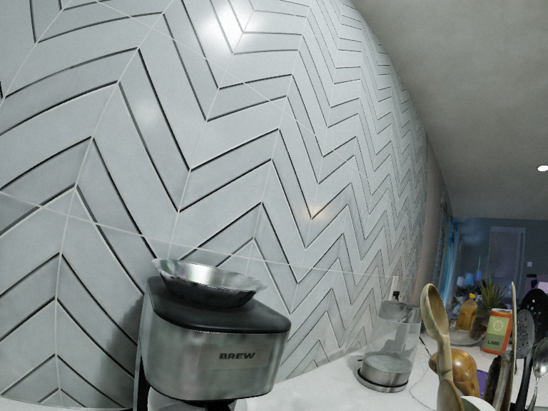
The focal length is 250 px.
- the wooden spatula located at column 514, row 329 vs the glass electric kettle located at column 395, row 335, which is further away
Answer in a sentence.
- In terms of distance to the camera, between the wooden spatula located at column 514, row 329 and the glass electric kettle located at column 395, row 335 the larger belongs to the glass electric kettle.
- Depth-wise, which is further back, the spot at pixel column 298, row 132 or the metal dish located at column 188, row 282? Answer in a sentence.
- Depth comparison of the spot at pixel column 298, row 132 and the metal dish located at column 188, row 282: the farther is the spot at pixel column 298, row 132.
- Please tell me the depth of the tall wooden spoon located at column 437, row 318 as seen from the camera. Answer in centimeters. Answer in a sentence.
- The z-distance from the camera to the tall wooden spoon located at column 437, row 318 is 24.3 centimetres.
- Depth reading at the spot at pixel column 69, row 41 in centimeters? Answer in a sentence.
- In this image, the depth of the spot at pixel column 69, row 41 is roughly 19.4 centimetres.
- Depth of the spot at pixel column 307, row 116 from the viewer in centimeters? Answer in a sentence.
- Relative to the camera, the spot at pixel column 307, row 116 sits at a depth of 52.7 centimetres.
